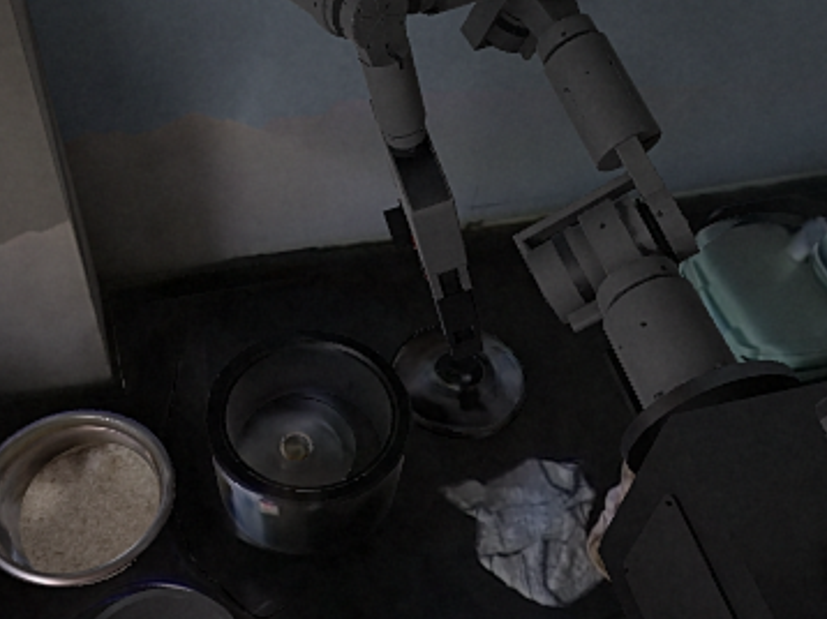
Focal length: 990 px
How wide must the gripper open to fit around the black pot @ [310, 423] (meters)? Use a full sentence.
The black pot @ [310, 423] is approximately 0.24 m in width.

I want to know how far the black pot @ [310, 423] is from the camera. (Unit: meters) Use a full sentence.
The picture puts the black pot @ [310, 423] at a depth of 1.25 m.

